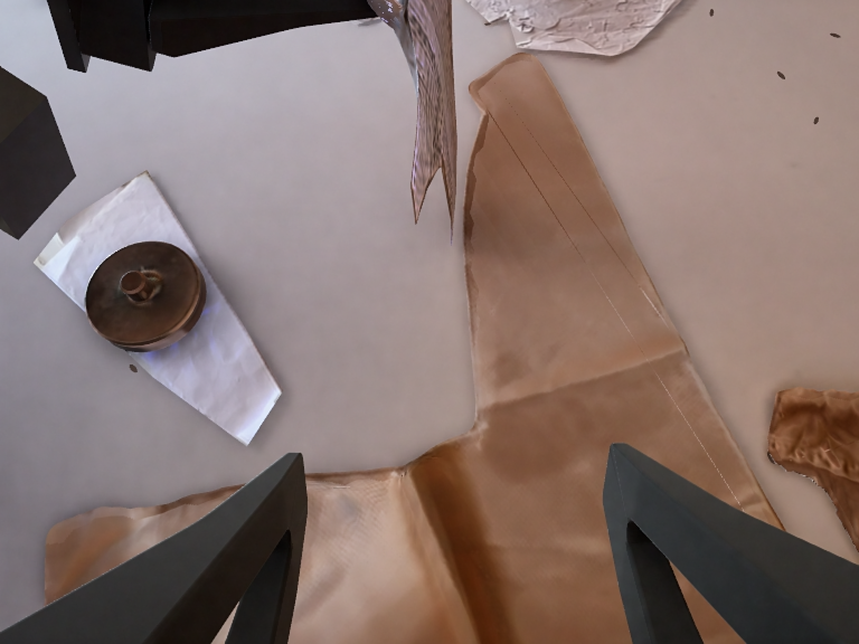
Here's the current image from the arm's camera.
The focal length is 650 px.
### Figure out whether the dark metal weight at pixel <122, 303> lies left or right of the hand.
left

### Figure out whether the point at <512, 100> lies left or right of the hand.
right

### Figure out whether the point at <395, 22> lies left or right of the hand.
left

### Figure out whether the point at <502, 233> lies left or right of the hand.
right

